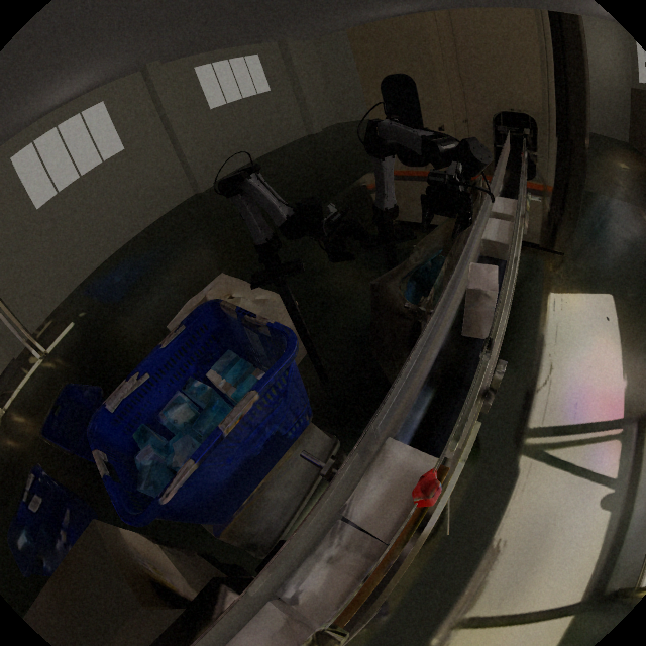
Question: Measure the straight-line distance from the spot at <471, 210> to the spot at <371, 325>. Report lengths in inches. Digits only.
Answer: 20.8

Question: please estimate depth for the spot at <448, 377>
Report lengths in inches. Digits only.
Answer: 20.6

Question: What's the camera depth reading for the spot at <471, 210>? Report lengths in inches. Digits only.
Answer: 19.6

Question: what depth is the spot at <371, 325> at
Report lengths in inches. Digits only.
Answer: 37.5

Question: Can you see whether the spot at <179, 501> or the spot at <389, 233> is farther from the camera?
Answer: spot at <389, 233>

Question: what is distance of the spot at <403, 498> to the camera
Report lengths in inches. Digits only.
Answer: 13.6

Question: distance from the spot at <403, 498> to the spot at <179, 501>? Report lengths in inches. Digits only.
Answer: 22.7

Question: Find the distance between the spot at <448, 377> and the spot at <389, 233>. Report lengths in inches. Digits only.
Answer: 25.3

